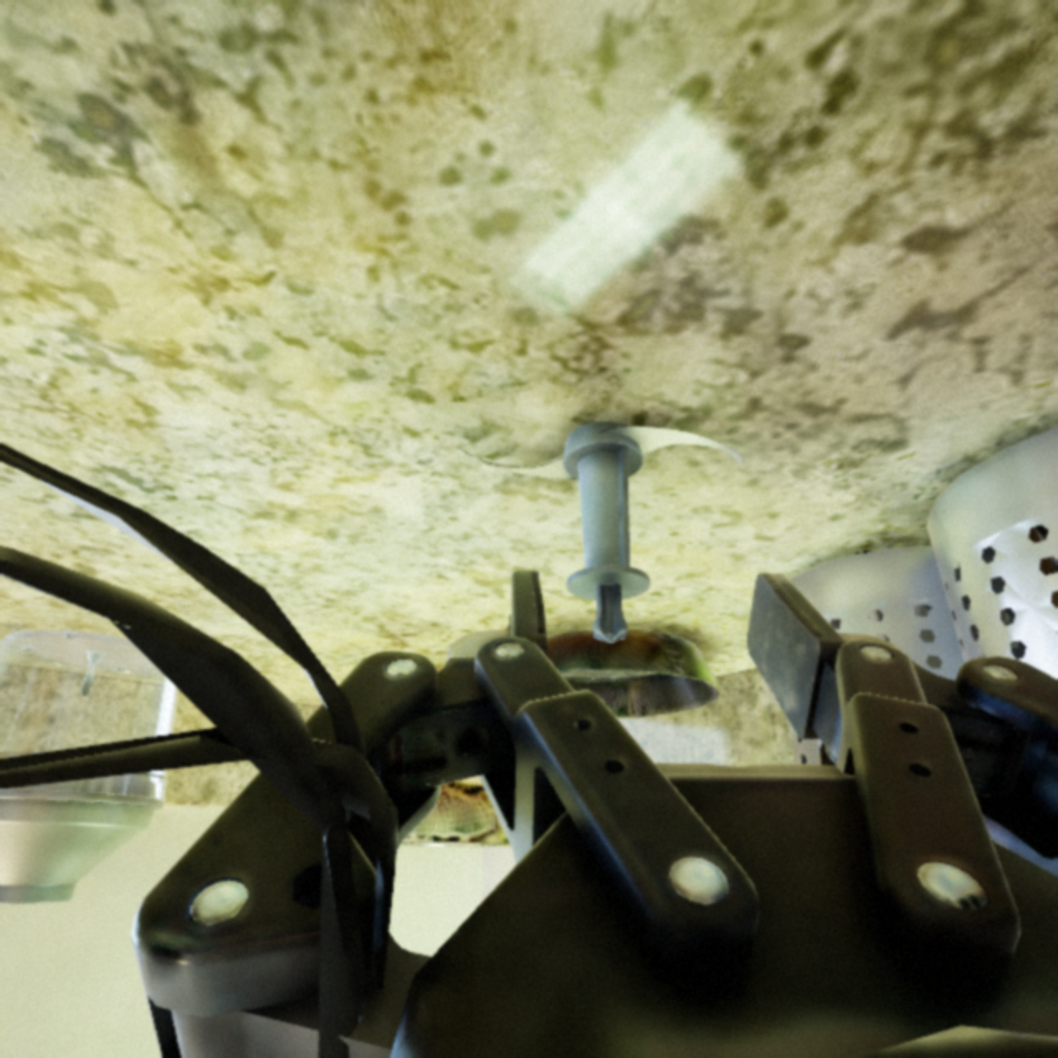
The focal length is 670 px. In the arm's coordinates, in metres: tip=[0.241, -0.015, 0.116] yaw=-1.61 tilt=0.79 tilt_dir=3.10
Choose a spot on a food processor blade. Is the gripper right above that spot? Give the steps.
Food processor blade: pixel (604, 471)
Going straight down, the gripper lands at: (626, 355)
Offset right in the image ≈ -0.003 m
Offset up in the image ≈ -0.038 m
Image right, in the arm's axes = (cos(yaw), sin(yaw)) = (cos(-1.61), sin(-1.61)) = (-0.039, -0.999)
Image up, in the arm's axes = (-sin(yaw), cos(yaw)) = (0.999, -0.039)
Move = offset right × image right + offset up × image up = -0.003 × (-0.039, -0.999) + (-0.038) × (0.999, -0.039) = (-0.038, 0.004) m
New position = tip + move = (0.241, -0.015) + (-0.038, 0.004) = (0.203, -0.011) m
Distance to move = √((-0.038)² + 0.004²) = 0.038 m
Lined up (within 0.02 m)? 0.038 ≥ 0.02, so no
